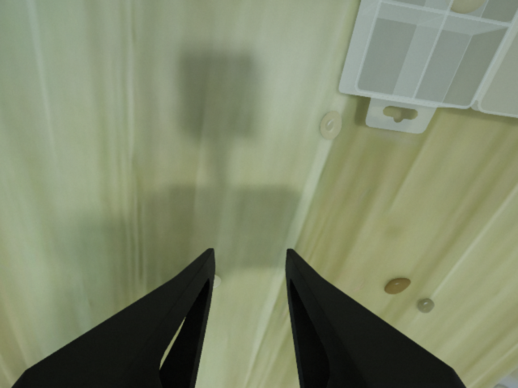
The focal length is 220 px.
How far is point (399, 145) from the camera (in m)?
0.14
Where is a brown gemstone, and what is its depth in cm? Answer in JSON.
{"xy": [393, 284], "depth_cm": 18.3}
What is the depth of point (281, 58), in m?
0.12
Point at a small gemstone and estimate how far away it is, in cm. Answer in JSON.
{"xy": [333, 119], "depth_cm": 12.6}
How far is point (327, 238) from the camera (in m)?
0.17
